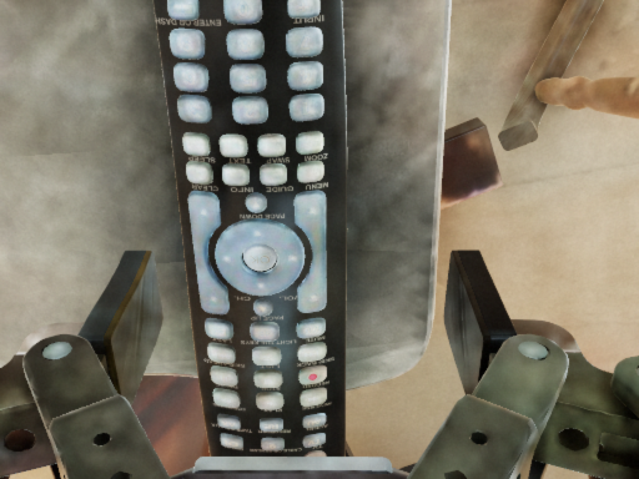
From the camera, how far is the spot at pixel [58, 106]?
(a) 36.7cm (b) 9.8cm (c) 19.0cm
(c)
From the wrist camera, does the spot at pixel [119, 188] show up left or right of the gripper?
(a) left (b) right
(a)
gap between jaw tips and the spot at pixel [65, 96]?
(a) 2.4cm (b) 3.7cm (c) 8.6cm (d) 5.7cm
(c)
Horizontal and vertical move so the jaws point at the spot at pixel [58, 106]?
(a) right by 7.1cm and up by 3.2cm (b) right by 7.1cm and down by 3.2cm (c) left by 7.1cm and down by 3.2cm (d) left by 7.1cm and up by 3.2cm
(d)
